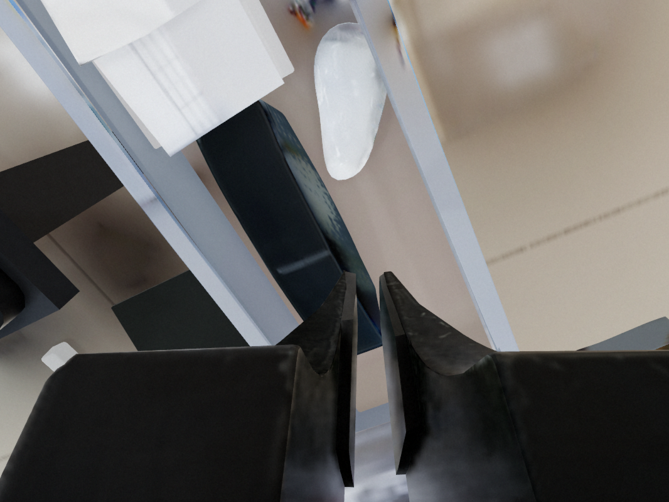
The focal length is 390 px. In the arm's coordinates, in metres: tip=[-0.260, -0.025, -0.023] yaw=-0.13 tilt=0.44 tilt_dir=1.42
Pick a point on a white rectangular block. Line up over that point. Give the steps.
White rectangular block: at (280, 57)
Going straight down, the gripper lands at: (359, 198)
Offset right in the image ≈ -0.032 m
Offset up in the image ≈ 0.068 m
Image right, in the arm's axes = (cos(yaw), sin(yaw)) = (cos(-0.13), sin(-0.13)) = (0.992, -0.130)
Image up, in the arm's axes = (-sin(yaw), cos(yaw)) = (0.130, 0.992)
Move = offset right · image right + offset up · image up = -0.032 · (0.992, -0.130) + 0.068 · (0.130, 0.992) = (-0.023, 0.072) m
Target = tip + move = (-0.260, -0.025) + (-0.023, 0.072) = (-0.283, 0.047) m
Length of the move = √((-0.023)² + 0.072²) = 0.076 m
Lined up before moving (within 0.02 m)? 0.076 ≥ 0.02, so no
